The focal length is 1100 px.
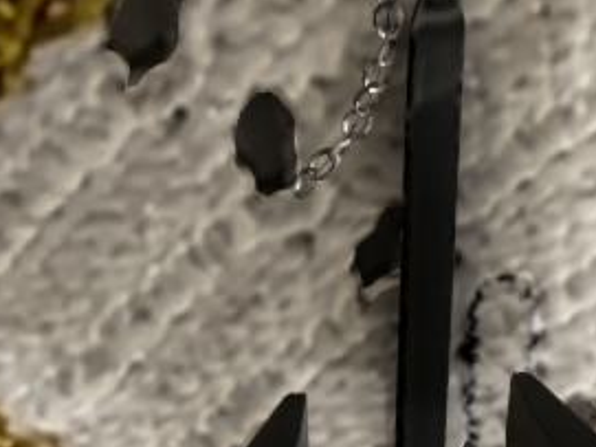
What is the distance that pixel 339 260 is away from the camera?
183 millimetres

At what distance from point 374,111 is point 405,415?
2.19 inches

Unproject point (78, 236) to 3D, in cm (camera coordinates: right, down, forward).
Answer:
(-3.6, 0.2, 18.3)

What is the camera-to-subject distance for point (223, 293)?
18.7 cm

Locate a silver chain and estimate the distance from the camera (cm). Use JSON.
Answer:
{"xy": [333, 153], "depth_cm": 16.9}

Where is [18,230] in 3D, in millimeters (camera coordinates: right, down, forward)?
(-45, 1, 183)

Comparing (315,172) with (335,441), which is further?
(335,441)

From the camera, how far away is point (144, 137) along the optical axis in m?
0.174

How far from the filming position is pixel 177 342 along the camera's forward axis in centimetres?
19.3

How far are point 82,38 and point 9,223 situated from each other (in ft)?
0.115

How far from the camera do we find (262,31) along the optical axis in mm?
164

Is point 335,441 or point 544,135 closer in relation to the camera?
point 544,135

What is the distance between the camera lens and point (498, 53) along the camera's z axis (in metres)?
0.164

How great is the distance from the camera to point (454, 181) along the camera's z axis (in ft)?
0.557

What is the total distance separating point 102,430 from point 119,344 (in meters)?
0.020

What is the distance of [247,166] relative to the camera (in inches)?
7.06

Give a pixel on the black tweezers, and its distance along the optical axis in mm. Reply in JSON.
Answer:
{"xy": [443, 73], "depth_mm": 162}
